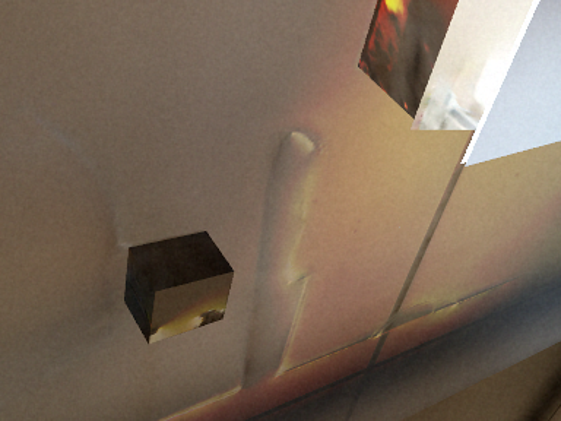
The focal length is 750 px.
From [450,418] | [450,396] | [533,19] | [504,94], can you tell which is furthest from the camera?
[450,418]

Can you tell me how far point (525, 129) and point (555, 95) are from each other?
0.018m

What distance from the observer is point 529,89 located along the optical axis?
28.0cm

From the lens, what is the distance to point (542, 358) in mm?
821

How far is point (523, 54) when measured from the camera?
0.861 feet

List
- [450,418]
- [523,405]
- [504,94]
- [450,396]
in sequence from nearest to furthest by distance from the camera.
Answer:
[504,94], [450,396], [450,418], [523,405]

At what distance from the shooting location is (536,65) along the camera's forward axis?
271 millimetres

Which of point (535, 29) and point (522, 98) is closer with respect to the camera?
point (535, 29)

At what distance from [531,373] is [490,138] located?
0.620 metres

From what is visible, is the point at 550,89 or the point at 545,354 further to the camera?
the point at 545,354

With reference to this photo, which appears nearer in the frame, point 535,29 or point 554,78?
point 535,29

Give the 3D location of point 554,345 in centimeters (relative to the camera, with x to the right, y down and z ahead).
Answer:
(30.3, 14.9, 81.1)

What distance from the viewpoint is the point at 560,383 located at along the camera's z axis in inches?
37.12

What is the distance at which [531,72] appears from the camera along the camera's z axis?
0.273 meters

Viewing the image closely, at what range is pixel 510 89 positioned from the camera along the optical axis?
10.75 inches

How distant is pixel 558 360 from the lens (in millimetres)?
862

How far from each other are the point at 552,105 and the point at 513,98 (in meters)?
0.030

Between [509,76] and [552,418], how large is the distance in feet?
3.020

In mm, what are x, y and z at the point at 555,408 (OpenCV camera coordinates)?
(385, 276, 1026)

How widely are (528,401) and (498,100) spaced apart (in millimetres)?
732

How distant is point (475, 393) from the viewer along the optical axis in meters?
0.770

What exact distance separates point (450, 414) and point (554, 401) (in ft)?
0.972

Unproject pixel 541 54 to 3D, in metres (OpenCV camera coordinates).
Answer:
(0.095, -0.057, 0.268)
